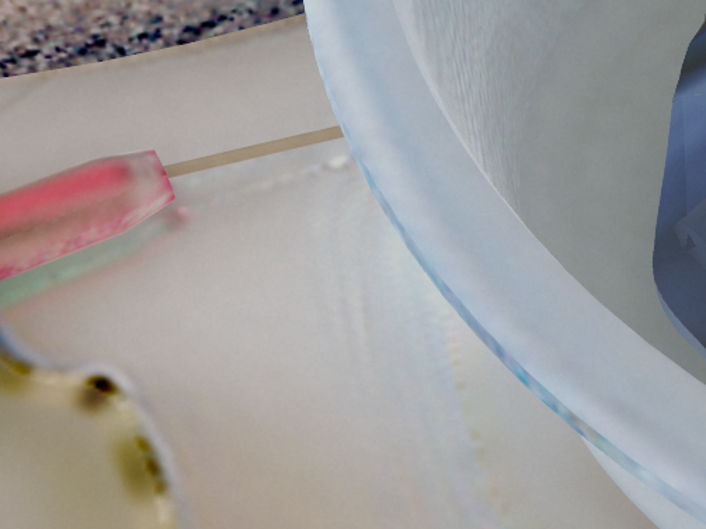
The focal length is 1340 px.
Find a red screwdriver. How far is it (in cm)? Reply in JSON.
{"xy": [110, 206], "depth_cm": 31.0}
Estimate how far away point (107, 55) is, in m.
0.348
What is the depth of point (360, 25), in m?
0.204
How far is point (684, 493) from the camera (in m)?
0.168
